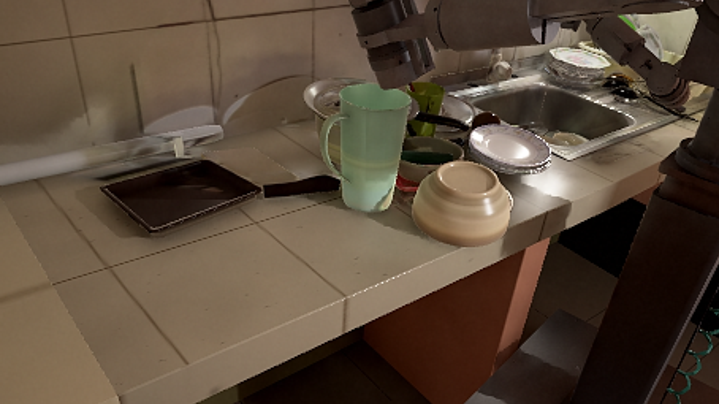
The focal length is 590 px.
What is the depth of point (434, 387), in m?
1.857
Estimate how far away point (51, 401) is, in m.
0.700
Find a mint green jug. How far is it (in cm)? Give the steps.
Pixel: (366, 165)
Opposite edges: (348, 205), (372, 84)
Apparent size = √((372 - 348)² + (205 - 84)²) = 123 px
Actual size ≈ 23.0 cm
Depth = focal length · actual size / apparent size = 590 · 23.0 / 123 = 110.3 cm
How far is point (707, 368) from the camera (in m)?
2.184
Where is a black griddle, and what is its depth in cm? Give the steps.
Pixel: (214, 189)
Opposite edges: (126, 212), (250, 180)
Apparent size = √((250 - 126)² + (212 - 180)²) = 128 px
Actual size ≈ 22.9 cm
Depth = focal length · actual size / apparent size = 590 · 22.9 / 128 = 105.6 cm
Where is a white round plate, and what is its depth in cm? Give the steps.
Pixel: (509, 151)
Opposite edges: (470, 135), (550, 155)
Apparent size = √((550 - 470)² + (155 - 135)²) = 82 px
Actual size ≈ 19.1 cm
Depth = focal length · actual size / apparent size = 590 · 19.1 / 82 = 137.4 cm
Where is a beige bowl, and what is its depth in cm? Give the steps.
Pixel: (482, 217)
Opposite edges: (411, 204), (509, 204)
Apparent size = 509 - 411 = 98 px
Actual size ≈ 18.1 cm
Depth = focal length · actual size / apparent size = 590 · 18.1 / 98 = 109.0 cm
